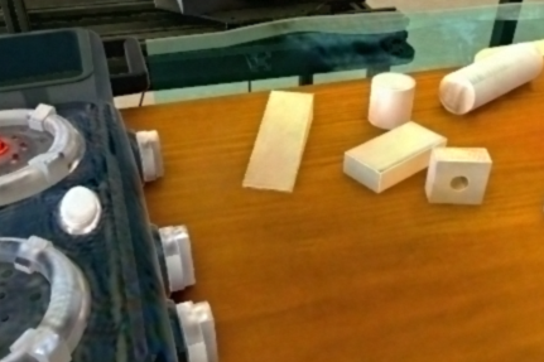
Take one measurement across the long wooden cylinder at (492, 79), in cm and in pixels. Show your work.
True size ≈ 2.9 cm
Opposite edges: (482, 59), (500, 95)
Size in the image = √((500 - 482)² + (95 - 59)²) = 40 px
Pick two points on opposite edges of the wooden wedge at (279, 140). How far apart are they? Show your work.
True size ≈ 3.2 cm
Opposite edges: (257, 134), (304, 147)
Size in the image = √((304 - 257)² + (147 - 134)²) = 49 px
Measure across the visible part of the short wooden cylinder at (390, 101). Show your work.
True size ≈ 4.0 cm
Opposite edges: (387, 128), (395, 72)
Size in the image = √((395 - 387)² + (128 - 72)²) = 57 px
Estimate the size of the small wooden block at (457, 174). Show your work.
True size ≈ 3.2 cm
Opposite edges: (428, 174), (489, 176)
Size in the image = √((489 - 428)² + (176 - 174)²) = 61 px
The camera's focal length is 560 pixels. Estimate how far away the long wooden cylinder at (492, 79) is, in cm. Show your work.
Distance from the camera = focal length × true size / size in the image = 560 × 2.9 / 40 = 40.6 cm
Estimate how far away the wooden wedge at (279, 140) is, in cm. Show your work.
Distance from the camera = focal length × true size / size in the image = 560 × 3.2 / 49 = 36.6 cm
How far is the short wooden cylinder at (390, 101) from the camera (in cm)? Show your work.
Distance from the camera = focal length × true size / size in the image = 560 × 4.0 / 57 = 39.3 cm
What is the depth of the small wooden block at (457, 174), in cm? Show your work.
Distance from the camera = focal length × true size / size in the image = 560 × 3.2 / 61 = 29.4 cm
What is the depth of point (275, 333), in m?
0.24
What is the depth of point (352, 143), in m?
0.37
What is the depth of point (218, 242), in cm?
29.3
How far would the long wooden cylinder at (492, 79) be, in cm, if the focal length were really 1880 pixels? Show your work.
Distance from the camera = focal length × true size / size in the image = 1880 × 2.9 / 40 = 136.3 cm
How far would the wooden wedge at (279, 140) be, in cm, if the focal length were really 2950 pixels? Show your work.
Distance from the camera = focal length × true size / size in the image = 2950 × 3.2 / 49 = 192.7 cm
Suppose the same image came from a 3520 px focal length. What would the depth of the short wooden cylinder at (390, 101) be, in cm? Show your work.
Distance from the camera = focal length × true size / size in the image = 3520 × 4.0 / 57 = 247.0 cm
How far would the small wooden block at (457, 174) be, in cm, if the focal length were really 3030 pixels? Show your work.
Distance from the camera = focal length × true size / size in the image = 3030 × 3.2 / 61 = 159.0 cm
